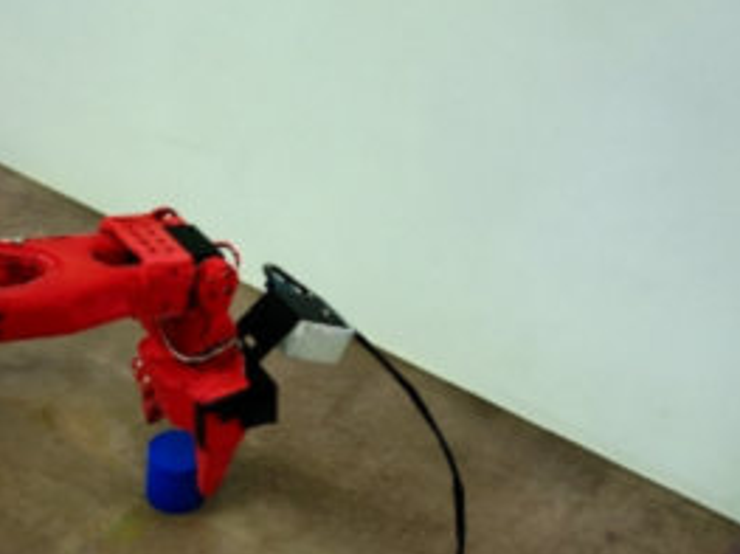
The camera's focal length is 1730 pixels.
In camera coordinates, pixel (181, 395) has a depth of 36.8 in.
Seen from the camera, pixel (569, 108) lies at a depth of 41.0 in.
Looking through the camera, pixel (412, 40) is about 42.6 in away.
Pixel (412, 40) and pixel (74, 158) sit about 13.3 in from each other.
